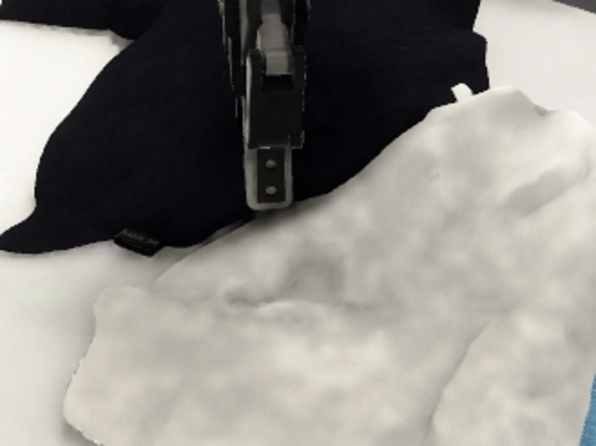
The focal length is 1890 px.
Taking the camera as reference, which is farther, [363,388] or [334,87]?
[334,87]

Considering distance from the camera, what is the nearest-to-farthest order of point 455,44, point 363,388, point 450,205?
point 363,388 < point 450,205 < point 455,44

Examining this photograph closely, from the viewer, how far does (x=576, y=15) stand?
1.148 m

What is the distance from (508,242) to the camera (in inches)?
32.45

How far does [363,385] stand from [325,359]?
2.5cm

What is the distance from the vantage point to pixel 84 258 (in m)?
0.906

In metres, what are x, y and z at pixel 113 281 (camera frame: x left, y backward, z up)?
(0.086, -0.887, -0.027)

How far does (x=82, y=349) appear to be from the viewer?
838 millimetres

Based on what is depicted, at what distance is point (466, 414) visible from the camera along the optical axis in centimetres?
73.3

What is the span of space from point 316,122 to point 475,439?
228 mm

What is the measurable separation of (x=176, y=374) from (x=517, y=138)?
191 millimetres

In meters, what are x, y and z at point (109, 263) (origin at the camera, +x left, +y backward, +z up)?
(0.089, -0.901, -0.019)

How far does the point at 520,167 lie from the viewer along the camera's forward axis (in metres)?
0.846

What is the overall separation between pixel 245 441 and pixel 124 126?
24.0cm

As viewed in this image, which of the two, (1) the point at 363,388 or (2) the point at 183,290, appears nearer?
(1) the point at 363,388

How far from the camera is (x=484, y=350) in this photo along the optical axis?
29.91 inches

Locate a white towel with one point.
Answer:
(357,318)

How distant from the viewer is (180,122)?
3.087 ft
